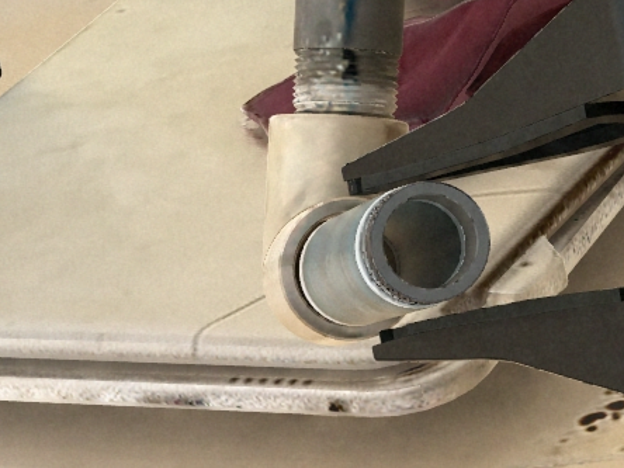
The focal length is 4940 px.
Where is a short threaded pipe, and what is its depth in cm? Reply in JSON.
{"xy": [420, 263], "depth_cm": 89.6}
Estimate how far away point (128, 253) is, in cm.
120.2
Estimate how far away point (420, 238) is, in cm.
88.9
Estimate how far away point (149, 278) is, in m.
1.19
